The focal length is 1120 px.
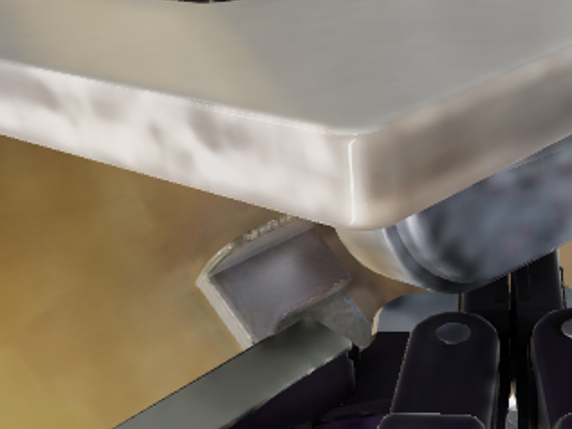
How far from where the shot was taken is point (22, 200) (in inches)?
13.46

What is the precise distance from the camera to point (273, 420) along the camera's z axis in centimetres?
13.3

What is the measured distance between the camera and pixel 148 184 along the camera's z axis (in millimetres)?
362

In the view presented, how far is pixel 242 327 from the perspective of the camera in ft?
1.106

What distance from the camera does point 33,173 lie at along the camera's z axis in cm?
34.8

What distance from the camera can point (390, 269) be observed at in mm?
140

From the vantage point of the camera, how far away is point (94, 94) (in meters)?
0.113

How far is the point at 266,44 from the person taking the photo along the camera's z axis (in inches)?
4.67
